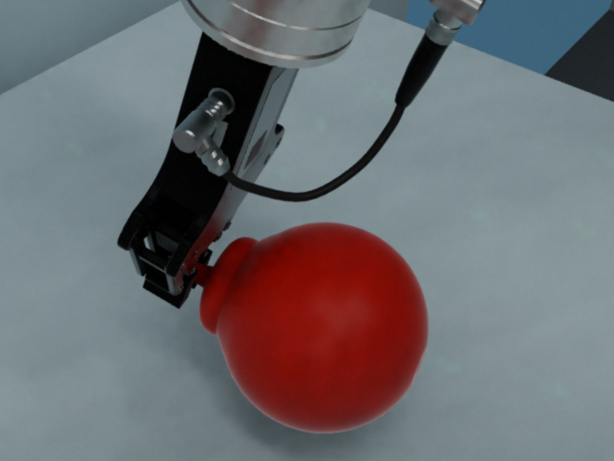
Query: For the log: distance between pixel (x=103, y=210) and pixel (x=65, y=249)? (in m)
Result: 0.037 m.
Query: Distance, pixel (x=132, y=434) to pixel (x=482, y=246)? (in m)
Result: 0.226 m.
Query: I'm trying to tell which is farther from the camera, pixel (x=132, y=434) or pixel (x=511, y=83).
Result: Pixel (x=511, y=83).
Query: Does pixel (x=482, y=246) lie farther from the camera than pixel (x=326, y=441)?
Result: Yes.
Query: Along the viewing direction, how far away is pixel (x=374, y=181)? (in m)
Result: 0.522 m.
Query: distance camera pixel (x=65, y=249)
(in m)
Result: 0.461 m.
Query: distance from camera to pixel (x=103, y=210)? (in m)
Result: 0.487 m.
